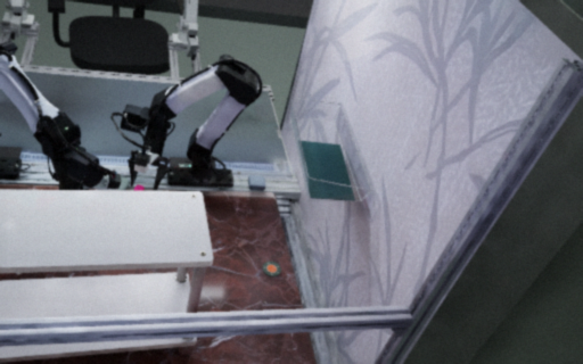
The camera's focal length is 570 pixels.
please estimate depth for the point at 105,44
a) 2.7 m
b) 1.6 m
a)

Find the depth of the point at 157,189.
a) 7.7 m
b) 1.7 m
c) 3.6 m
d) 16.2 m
b)

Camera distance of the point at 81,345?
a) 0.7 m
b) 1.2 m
b)

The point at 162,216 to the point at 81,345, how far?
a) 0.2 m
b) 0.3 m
b)

